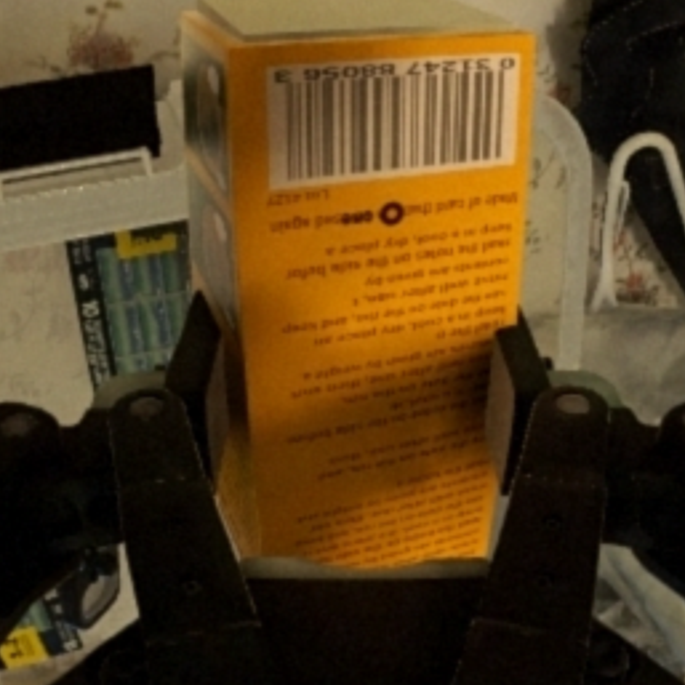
Pixel (259, 43) has a depth from the camera of 107mm.
The distance from pixel (467, 307) to the white clothes hanger at pixel (617, 177) is 420mm.
The segment joining pixel (313, 449) and pixel (227, 651) has a length of 68mm.
Seen from the camera, of pixel (313, 449) and pixel (550, 41) the further one is pixel (550, 41).
The distance between the lens and pixel (227, 651) is 76mm.
Seen from the camera, the white clothes hanger at pixel (617, 177) lies at a depth of 514mm.
In this photo, of pixel (163, 270) and pixel (467, 307), the one closer to the camera is pixel (467, 307).
